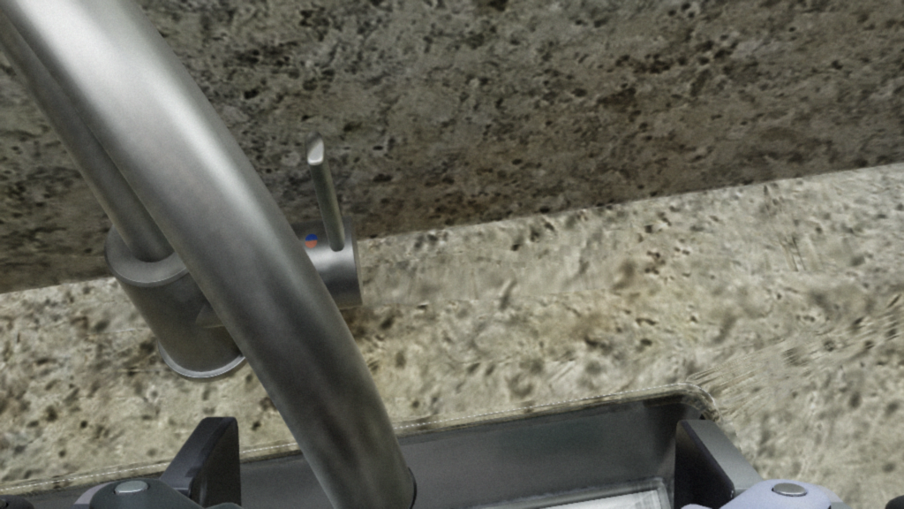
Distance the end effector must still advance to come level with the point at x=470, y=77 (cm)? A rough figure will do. 28
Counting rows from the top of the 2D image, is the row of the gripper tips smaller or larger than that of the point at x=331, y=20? larger
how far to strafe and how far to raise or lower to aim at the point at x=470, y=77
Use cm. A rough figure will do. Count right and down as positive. [+1, -9]
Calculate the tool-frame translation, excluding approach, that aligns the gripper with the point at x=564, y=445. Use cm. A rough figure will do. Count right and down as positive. [+7, +13]
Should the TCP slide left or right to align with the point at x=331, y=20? left
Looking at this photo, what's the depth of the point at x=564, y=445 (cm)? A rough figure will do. 58
